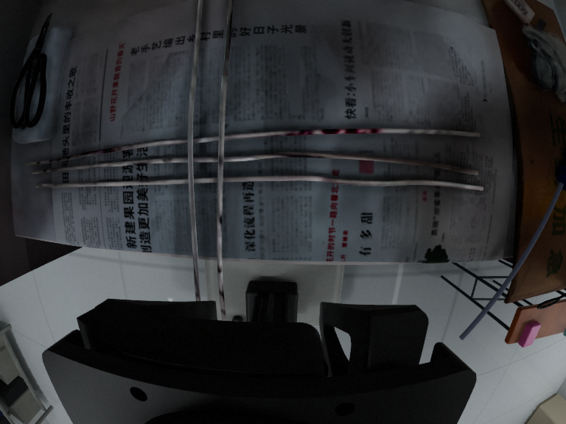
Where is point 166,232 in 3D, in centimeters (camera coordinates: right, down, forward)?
(-11.6, 2.0, 24.4)

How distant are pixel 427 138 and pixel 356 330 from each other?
0.721ft

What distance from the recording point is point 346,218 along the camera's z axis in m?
0.240

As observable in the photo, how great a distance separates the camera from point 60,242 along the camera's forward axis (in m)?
0.249

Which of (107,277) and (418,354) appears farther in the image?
(107,277)

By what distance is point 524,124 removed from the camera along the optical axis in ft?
0.665

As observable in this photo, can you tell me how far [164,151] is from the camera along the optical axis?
0.758ft

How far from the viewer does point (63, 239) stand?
246 mm

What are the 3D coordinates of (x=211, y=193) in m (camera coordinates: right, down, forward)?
(-0.066, -0.017, 0.238)

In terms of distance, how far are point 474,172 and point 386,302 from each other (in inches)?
38.63

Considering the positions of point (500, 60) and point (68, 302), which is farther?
point (68, 302)

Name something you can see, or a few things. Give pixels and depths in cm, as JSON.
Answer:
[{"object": "glue stick", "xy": [493, 298], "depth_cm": 23.0}, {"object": "white rounded rectangular box", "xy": [55, 38], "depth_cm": 18.2}, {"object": "black scissors", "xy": [26, 105], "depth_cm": 18.8}, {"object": "rolled paper strip", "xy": [307, 178], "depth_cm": 22.4}, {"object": "grey rag", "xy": [544, 76], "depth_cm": 17.3}]

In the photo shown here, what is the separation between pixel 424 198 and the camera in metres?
0.235

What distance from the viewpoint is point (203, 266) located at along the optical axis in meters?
1.033

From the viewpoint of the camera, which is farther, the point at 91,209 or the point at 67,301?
the point at 67,301

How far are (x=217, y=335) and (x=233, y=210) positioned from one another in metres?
0.186

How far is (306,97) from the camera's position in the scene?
0.729ft

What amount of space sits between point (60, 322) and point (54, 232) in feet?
5.087
